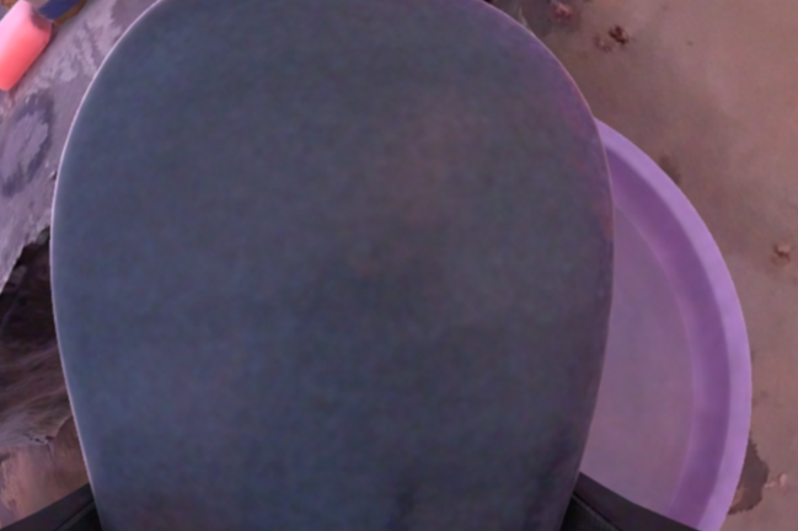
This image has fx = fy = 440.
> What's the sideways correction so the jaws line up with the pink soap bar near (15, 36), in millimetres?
left by 235 millimetres
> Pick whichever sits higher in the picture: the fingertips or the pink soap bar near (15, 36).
the pink soap bar near (15, 36)
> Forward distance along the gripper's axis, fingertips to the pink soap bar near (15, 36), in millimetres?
roughly 218 millimetres
